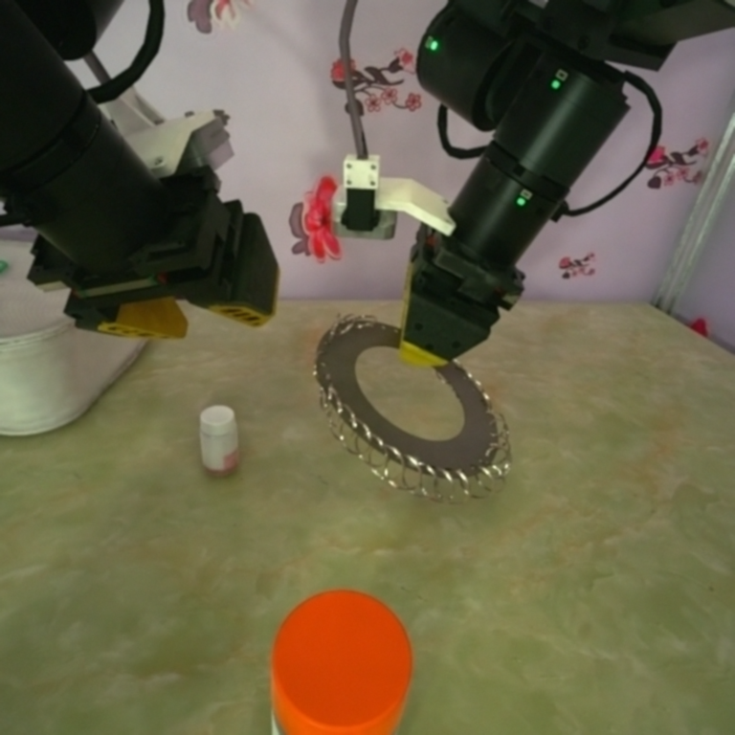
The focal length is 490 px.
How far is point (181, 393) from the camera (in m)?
0.492
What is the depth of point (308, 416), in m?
0.479
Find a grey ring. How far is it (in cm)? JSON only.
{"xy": [409, 449], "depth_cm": 28.9}
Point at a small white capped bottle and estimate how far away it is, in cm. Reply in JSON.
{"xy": [227, 457], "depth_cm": 39.1}
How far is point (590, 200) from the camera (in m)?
0.753
